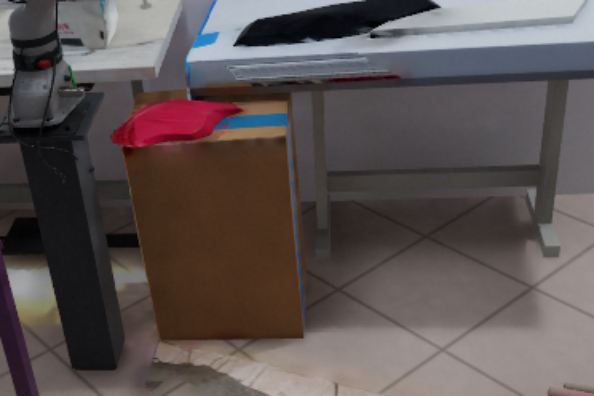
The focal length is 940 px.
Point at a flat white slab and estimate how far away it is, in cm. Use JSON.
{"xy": [441, 21], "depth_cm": 252.4}
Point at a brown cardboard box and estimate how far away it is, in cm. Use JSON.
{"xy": [187, 227], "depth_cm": 254.7}
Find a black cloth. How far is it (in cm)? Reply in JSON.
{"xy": [318, 23], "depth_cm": 259.9}
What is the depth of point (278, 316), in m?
2.68
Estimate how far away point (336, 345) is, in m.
2.68
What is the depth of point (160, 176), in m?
2.47
